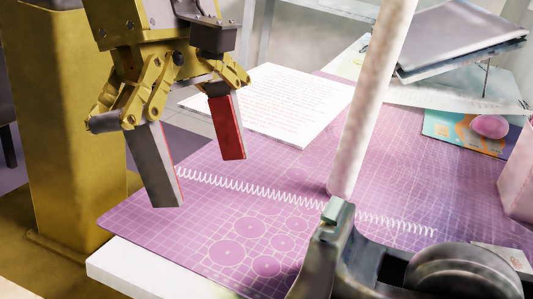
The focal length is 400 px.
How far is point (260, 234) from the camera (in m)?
0.393
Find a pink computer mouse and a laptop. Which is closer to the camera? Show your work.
Pink computer mouse: at (481, 123), depth: about 68.9 cm
Laptop: at (448, 45), depth: about 83.8 cm
Depths: 68.9 < 83.8
Closer to the camera: pink computer mouse
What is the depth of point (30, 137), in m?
0.757
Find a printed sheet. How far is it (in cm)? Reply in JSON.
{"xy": [448, 99], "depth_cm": 77.7}
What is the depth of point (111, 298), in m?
0.803
